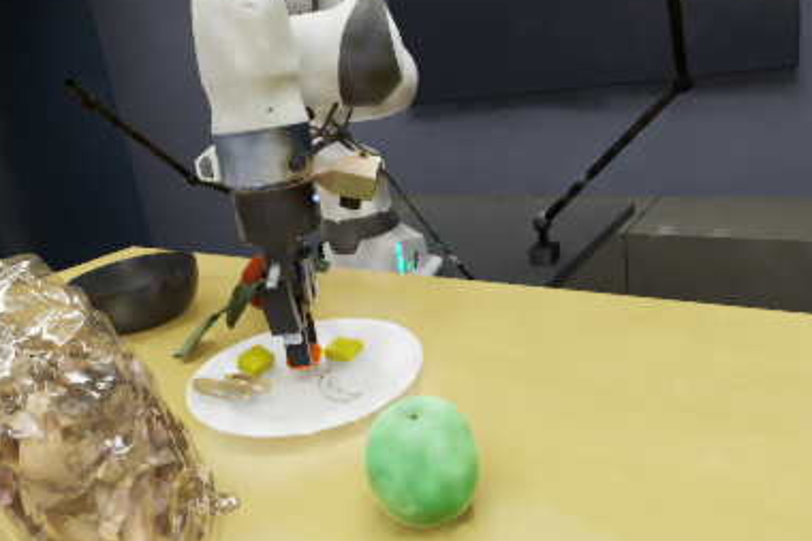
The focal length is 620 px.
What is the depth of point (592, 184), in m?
2.282
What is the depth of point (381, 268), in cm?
94.9
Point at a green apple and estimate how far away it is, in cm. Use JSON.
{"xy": [424, 456], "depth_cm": 36.9}
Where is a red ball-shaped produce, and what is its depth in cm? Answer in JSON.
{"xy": [253, 272], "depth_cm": 76.1}
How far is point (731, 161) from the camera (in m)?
1.990
